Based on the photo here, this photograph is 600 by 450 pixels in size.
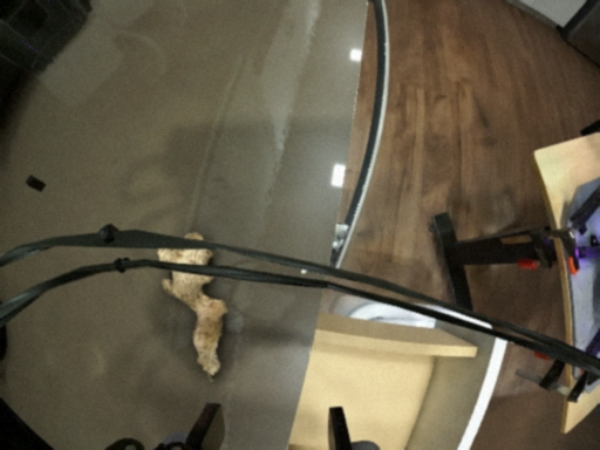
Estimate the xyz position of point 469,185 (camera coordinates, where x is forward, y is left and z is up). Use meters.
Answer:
(1.119, -0.798, 0.185)

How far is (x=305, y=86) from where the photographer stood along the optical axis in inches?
8.73

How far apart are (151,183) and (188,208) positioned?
0.046 m

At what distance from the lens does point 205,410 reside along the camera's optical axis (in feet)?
0.345

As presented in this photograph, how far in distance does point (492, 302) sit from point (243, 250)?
137.6 centimetres

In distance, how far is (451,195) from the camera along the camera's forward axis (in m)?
1.117

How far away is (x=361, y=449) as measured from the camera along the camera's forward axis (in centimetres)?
8.3

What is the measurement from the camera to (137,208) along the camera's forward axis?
0.698 ft

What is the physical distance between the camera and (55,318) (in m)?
0.201

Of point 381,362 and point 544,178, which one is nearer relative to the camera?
point 381,362

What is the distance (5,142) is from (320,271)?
0.535m

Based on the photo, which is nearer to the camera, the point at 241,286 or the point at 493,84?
the point at 241,286

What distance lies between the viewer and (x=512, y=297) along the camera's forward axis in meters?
1.030

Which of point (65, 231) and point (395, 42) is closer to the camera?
point (65, 231)

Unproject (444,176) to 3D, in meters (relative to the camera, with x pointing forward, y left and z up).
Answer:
(1.131, -0.664, 0.223)

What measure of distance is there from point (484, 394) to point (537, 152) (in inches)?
18.15

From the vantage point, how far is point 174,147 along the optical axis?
21.9 cm
